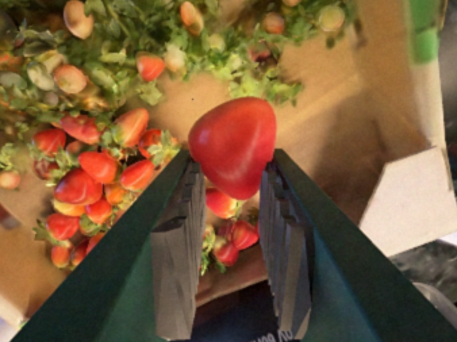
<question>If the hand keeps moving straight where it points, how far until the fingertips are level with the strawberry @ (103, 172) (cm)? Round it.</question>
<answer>Approx. 10cm</answer>
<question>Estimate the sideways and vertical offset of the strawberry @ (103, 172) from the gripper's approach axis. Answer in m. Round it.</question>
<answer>0.10m left and 0.03m down</answer>
